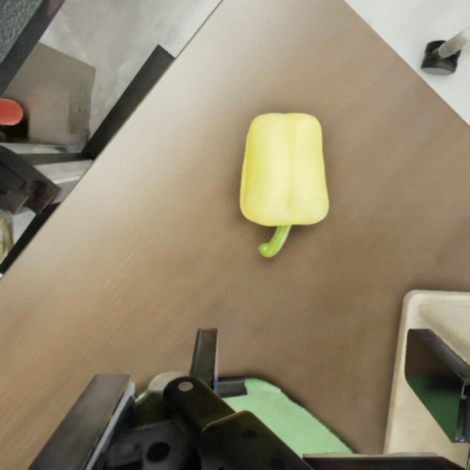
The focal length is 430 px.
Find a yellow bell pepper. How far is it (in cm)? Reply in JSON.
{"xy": [272, 186], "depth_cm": 20.9}
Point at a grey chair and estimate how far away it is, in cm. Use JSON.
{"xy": [432, 63], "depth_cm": 85.2}
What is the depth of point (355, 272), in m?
0.263
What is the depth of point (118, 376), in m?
0.110
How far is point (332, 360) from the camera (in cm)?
27.5
